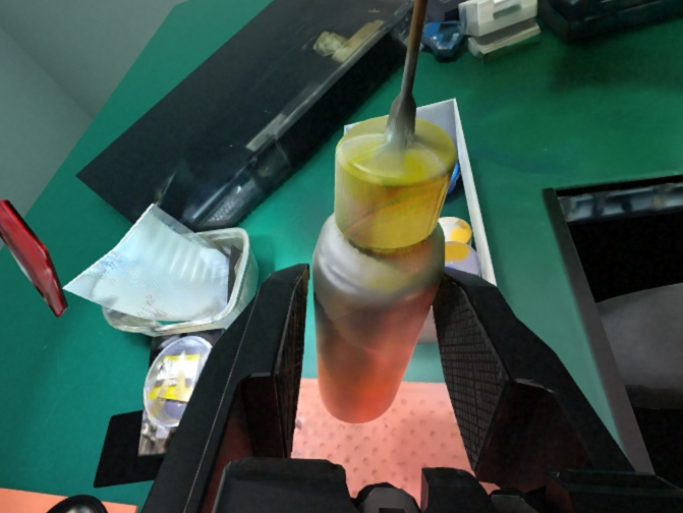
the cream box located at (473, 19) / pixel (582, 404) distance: 0.411 meters
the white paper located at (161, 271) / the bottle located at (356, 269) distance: 0.199 meters
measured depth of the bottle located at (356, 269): 0.076 meters
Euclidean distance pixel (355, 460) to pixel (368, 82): 0.353 meters
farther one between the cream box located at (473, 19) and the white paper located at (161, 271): the cream box
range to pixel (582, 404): 0.059 meters
